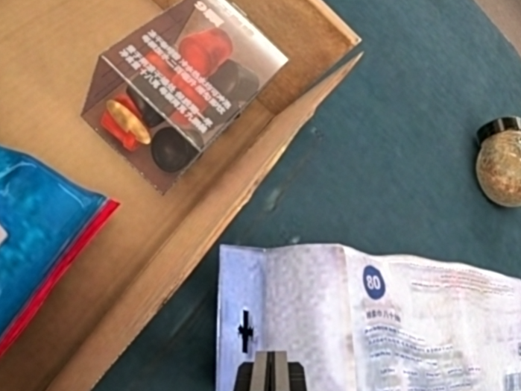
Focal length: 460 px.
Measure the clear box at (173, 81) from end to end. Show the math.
Physical size ~ 13.2 cm
Endpoints: (111, 146), (242, 11)
Size in the image = sqrt((242 - 111)**2 + (146 - 11)**2) = 188 px
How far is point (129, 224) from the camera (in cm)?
29.5
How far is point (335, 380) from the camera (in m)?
0.21
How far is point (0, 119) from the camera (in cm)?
27.3
